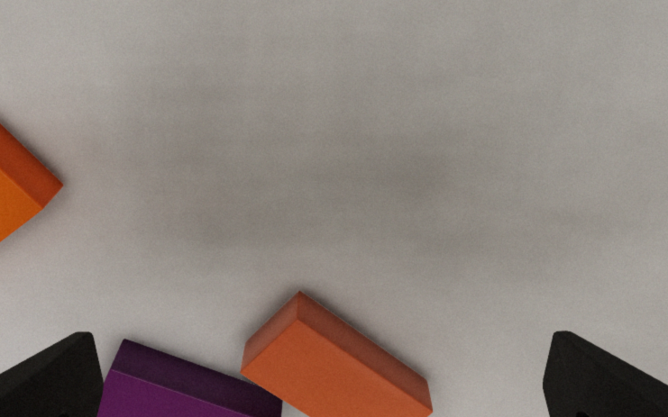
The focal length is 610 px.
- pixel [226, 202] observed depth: 7 inches
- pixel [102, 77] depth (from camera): 6 inches
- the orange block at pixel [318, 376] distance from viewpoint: 7 inches
